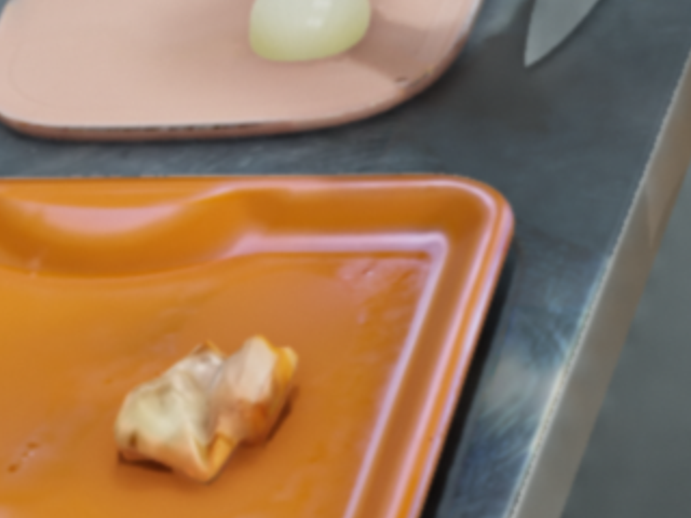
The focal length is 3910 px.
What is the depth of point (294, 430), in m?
1.445
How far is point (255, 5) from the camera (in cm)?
171.5
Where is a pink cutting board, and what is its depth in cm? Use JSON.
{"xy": [91, 33], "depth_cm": 174.0}
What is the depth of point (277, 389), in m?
1.442
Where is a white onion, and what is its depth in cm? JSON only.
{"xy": [322, 18], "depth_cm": 169.4}
